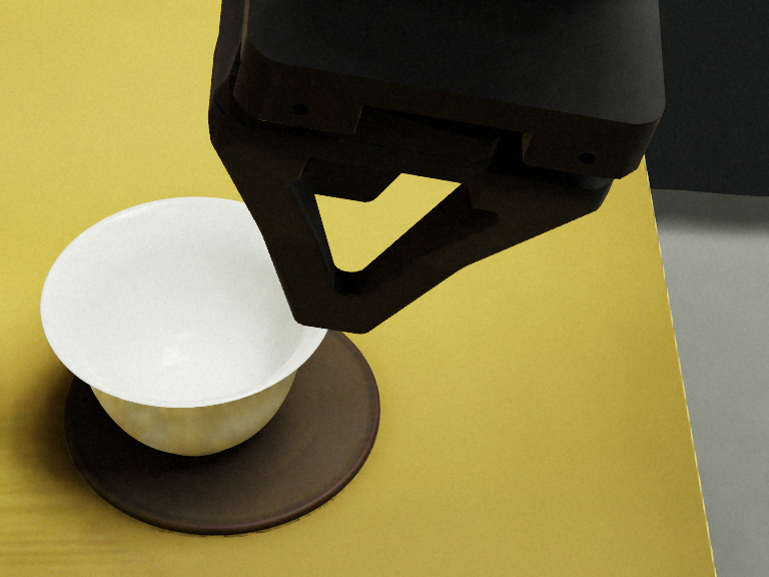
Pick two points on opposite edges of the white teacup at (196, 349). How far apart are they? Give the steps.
Real size: about 8.3 cm
Endpoints: (109, 216), (252, 435)
Size in the image = sqrt((252 - 109)^2 + (435 - 216)^2) = 262 px
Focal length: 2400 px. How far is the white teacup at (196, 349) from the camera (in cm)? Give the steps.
Distance = focal length * real size / size in the image = 2400 * 8.3 / 262 = 76.0 cm
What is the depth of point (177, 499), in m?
0.727
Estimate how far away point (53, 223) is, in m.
0.818
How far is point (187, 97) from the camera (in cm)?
86.5
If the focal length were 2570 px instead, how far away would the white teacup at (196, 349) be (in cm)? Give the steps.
Distance = focal length * real size / size in the image = 2570 * 8.3 / 262 = 81.4 cm
